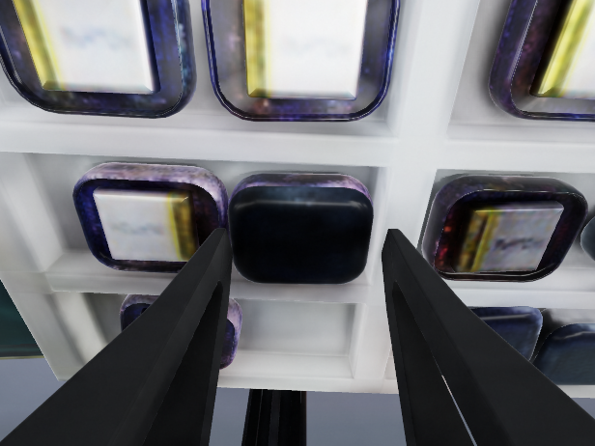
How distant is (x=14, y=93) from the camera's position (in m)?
0.094

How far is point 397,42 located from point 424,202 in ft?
0.153

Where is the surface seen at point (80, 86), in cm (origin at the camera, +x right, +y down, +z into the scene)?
(-5.5, -3.5, 8.1)

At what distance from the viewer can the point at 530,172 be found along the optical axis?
105mm

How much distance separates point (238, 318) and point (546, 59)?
13.0 cm

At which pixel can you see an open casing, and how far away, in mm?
(316, 61), 76 mm

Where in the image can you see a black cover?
(285,221)

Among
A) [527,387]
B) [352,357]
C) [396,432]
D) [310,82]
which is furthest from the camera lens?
[396,432]

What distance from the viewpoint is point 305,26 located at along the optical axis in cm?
7.2

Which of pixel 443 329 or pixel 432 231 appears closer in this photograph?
pixel 443 329

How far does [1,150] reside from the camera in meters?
0.093

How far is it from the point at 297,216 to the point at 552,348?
0.394 feet

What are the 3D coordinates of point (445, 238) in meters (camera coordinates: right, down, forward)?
(0.051, 0.005, 0.111)

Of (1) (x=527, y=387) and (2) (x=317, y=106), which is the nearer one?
(1) (x=527, y=387)

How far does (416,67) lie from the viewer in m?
0.077

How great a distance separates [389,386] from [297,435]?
45.6 centimetres

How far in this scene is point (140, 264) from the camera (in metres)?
0.120

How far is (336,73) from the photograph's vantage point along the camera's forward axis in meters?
0.078

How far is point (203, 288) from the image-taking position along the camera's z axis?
0.258ft
